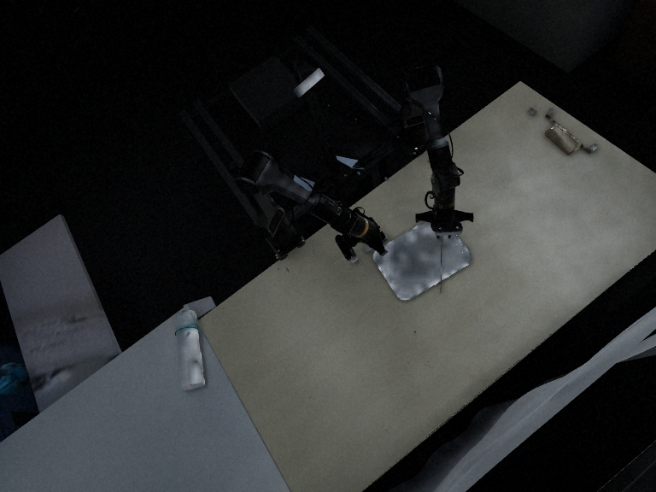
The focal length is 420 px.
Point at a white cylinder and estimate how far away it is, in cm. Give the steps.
Location: (185, 326)
Opposite edges: (184, 310), (193, 389)
Apparent size = √((193 - 184)² + (389 - 310)²) = 80 px
True size ≈ 24.2 cm
Distance = focal length × true size / apparent size = 420 × 24.2 / 80 = 127.0 cm
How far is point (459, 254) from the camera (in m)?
1.291
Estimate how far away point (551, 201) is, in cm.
130.5
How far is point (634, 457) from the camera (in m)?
1.611
